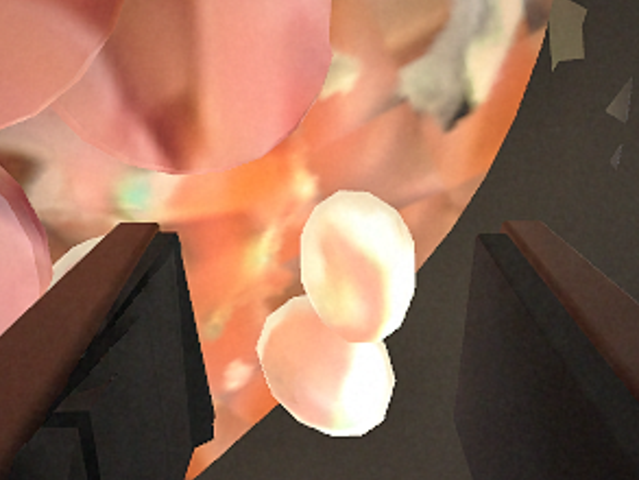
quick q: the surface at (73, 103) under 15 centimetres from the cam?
Yes
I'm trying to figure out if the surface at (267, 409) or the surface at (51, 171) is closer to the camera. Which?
surface at (51, 171)
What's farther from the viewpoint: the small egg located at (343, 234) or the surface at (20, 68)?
small egg located at (343, 234)
